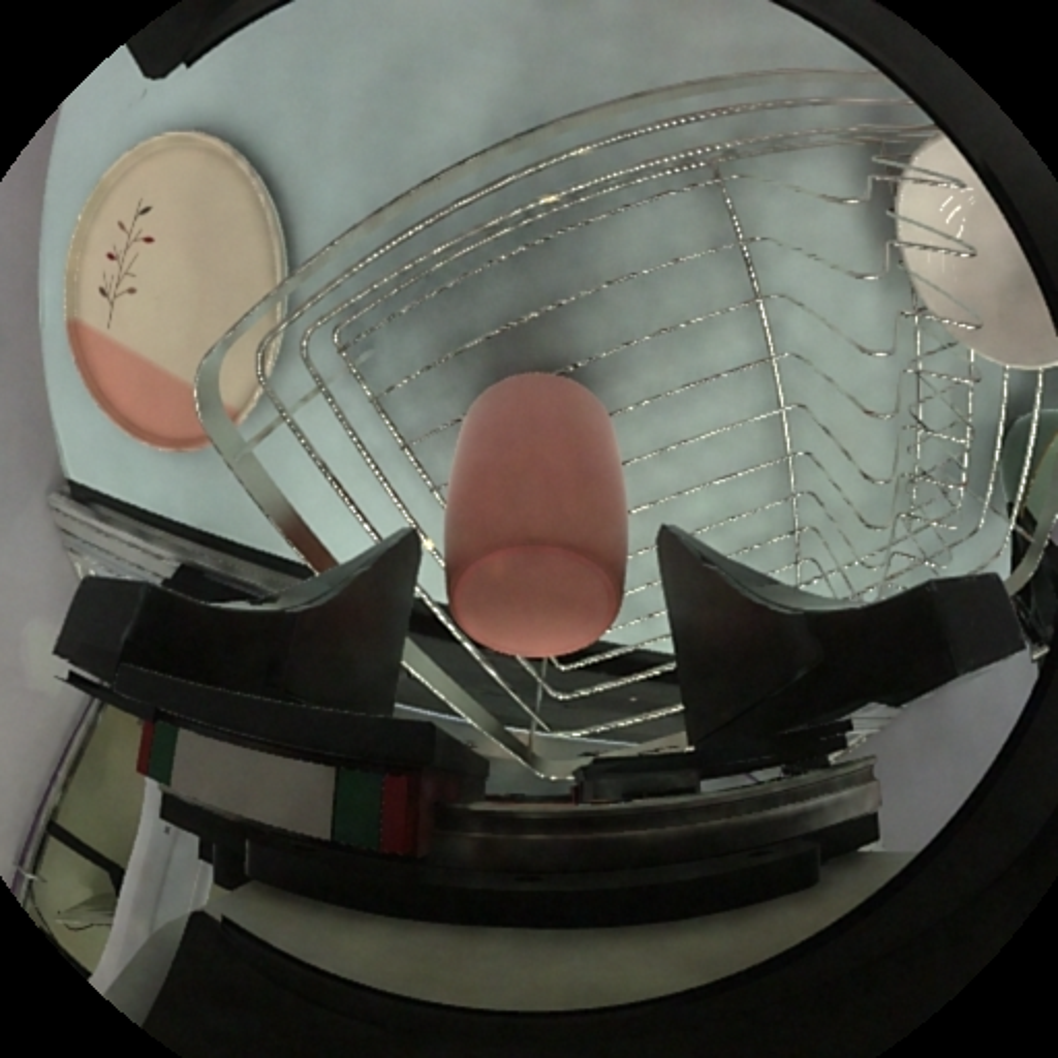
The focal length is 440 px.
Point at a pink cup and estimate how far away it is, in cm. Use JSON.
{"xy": [556, 552], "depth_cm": 11.6}
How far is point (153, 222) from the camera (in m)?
0.142
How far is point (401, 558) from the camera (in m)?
0.134
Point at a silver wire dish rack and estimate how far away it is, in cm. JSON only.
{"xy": [273, 509], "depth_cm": 13.8}
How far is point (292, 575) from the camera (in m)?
0.334
